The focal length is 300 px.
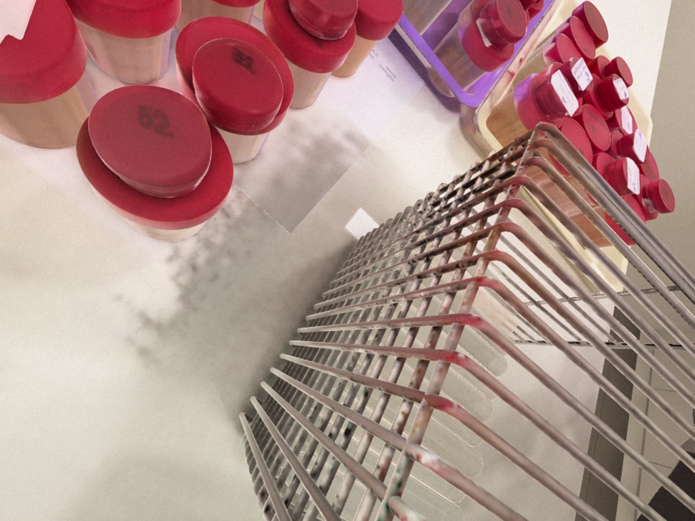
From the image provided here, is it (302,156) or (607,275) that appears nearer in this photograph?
(302,156)

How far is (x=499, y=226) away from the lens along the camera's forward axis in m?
0.077

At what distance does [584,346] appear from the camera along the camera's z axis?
18.9 cm

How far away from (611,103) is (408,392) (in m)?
0.425

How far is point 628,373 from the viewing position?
0.261 ft

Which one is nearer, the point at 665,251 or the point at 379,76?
the point at 665,251

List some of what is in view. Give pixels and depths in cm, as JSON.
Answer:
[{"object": "metal wire rack", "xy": [305, 358], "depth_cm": 14.9}, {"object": "small red cylinder", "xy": [170, 148], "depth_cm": 10.7}]

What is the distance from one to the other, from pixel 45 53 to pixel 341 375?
15.8cm

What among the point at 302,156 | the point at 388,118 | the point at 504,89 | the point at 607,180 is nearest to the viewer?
the point at 302,156

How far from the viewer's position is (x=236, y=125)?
0.133 meters

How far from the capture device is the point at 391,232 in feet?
0.520

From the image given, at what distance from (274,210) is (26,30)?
124 millimetres

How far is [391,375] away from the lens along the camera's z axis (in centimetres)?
7.6

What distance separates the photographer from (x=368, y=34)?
7.94 inches

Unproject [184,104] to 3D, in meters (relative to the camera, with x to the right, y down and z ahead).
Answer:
(-0.061, -0.059, 0.112)

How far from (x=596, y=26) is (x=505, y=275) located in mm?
406

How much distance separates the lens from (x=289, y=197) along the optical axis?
0.206 metres

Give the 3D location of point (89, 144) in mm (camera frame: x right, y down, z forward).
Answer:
(-96, -43, 111)
